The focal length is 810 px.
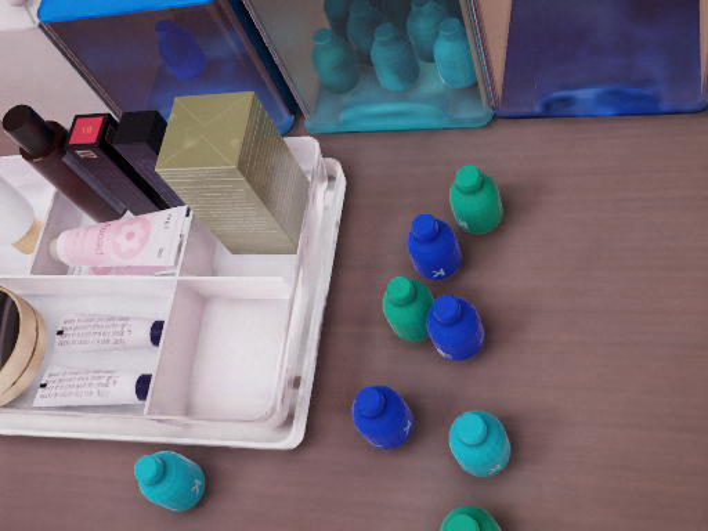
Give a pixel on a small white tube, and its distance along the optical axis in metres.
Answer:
(109, 385), 0.445 metres

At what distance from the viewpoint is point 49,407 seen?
1.540ft

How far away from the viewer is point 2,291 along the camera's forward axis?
48.4 cm

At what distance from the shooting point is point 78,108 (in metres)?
0.557

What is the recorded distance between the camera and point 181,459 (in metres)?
0.408

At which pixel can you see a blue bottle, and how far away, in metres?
(469, 331), 0.393 metres

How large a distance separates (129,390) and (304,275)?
0.114m

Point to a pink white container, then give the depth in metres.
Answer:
(104,242), 0.472 metres

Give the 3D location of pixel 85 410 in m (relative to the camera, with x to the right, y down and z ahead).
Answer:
(-0.154, 0.083, 0.461)

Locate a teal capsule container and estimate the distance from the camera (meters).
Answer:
(497,445), 0.363 meters

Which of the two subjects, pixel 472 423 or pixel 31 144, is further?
pixel 31 144

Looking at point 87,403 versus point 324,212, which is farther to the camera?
point 324,212

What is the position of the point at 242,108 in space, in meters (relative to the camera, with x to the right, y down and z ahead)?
(-0.055, -0.078, 0.401)

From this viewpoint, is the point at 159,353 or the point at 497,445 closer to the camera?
the point at 497,445

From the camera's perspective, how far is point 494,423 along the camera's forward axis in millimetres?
366

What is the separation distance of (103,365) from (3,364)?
5.4cm

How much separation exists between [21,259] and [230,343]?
0.172m

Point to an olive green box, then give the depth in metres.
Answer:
[271,185], 0.425 metres

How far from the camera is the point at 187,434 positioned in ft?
1.439

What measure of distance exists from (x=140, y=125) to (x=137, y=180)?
4.7 centimetres

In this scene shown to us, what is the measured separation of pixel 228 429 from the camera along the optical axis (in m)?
0.433

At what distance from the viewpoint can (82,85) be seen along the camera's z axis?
53.1 cm
